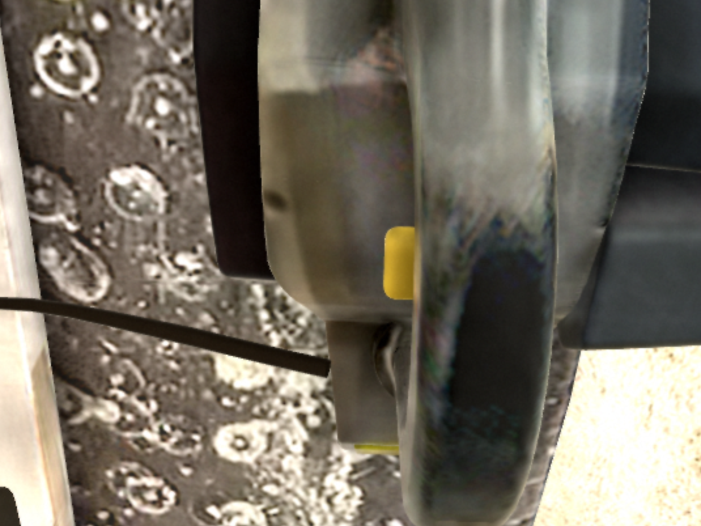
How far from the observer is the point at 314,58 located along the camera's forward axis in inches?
8.75

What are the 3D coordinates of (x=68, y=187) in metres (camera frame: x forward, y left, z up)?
(0.344, 0.108, 0.029)

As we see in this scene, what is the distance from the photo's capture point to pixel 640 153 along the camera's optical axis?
9.41 inches

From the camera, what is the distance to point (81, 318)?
1.019ft

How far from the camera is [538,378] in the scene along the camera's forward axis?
0.189m

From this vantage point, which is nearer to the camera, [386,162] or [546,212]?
[546,212]

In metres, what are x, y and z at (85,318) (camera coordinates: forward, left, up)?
(0.310, 0.092, -0.019)

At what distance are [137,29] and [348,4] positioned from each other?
4.69 inches

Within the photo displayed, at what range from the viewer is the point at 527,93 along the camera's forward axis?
18.5cm

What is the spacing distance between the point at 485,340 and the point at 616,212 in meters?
0.091

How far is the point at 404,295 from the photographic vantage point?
210mm

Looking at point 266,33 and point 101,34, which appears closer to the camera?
point 266,33

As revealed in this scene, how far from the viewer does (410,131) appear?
233 mm

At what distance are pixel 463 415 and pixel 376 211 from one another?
0.079 meters

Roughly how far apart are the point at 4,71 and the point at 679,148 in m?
0.231

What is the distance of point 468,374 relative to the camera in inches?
7.39

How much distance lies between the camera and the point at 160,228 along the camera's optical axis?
35.1cm

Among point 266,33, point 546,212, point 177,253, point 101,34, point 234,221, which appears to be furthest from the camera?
point 177,253

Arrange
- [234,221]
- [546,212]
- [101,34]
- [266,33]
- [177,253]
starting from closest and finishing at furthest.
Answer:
[546,212], [266,33], [234,221], [101,34], [177,253]

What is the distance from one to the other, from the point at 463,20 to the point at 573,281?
0.366ft

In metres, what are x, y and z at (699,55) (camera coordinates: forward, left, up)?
(0.224, -0.089, 0.053)

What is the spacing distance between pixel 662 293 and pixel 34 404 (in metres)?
0.249

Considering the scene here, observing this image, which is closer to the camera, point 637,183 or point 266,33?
point 266,33
